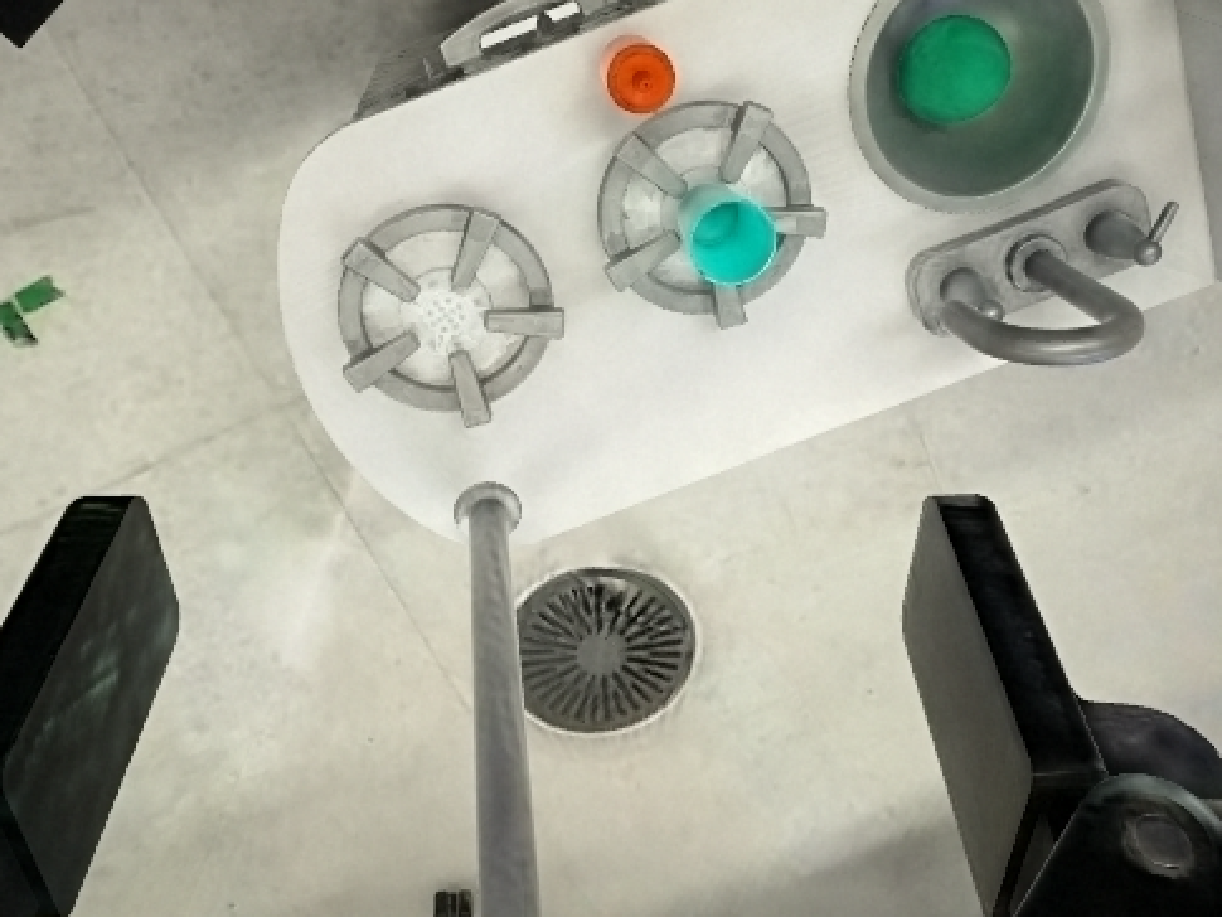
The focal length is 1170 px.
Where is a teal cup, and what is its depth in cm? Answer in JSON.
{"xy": [734, 245], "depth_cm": 69.6}
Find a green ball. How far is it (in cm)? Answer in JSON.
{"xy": [948, 66], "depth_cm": 70.9}
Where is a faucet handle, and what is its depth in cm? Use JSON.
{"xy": [1107, 243], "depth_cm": 72.0}
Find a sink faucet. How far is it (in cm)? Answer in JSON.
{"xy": [1130, 328], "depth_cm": 60.8}
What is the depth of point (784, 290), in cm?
74.6
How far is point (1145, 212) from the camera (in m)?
0.741
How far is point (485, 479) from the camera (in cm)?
76.8
